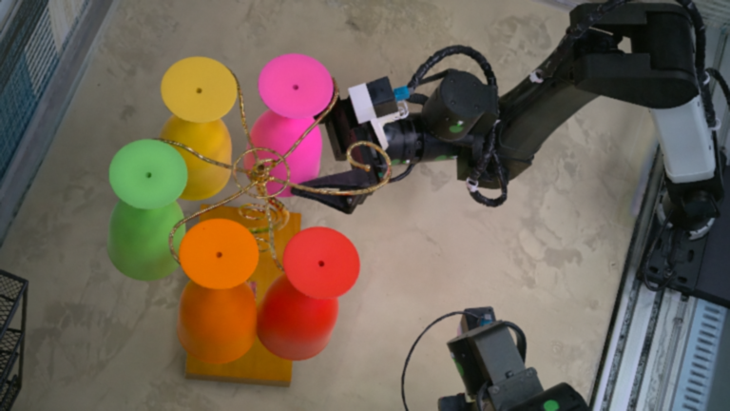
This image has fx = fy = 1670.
does point (x=698, y=255) sit closer to the lens than the red wine glass at pixel (x=326, y=264) does
1: Yes
2: No
2
In this picture, how far from the camera is the wine glass rack at pixel (x=277, y=225)?
1: 0.22 m
2: 1.75 m
3: 0.43 m
4: 0.87 m
2
Distance of the green wine glass at pixel (x=157, y=171) from the lens?
1: 1.61 m
2: 0.74 m
1
Tell me the distance from the viewpoint to point (x=203, y=179).
1: 1.74 m
2: 16.50 m
3: 7.80 m
4: 3.69 m
1
How far off is the orange wine glass at pixel (x=206, y=300) from whoever took this picture?
1: 3.11 m
2: 1.63 m
3: 0.86 m
4: 5.92 m
2
Say the depth of the black mesh shelf organizer at pixel (x=23, y=332).
1: 1.62 m
2: 3.21 m
3: 0.82 m
4: 0.41 m
1
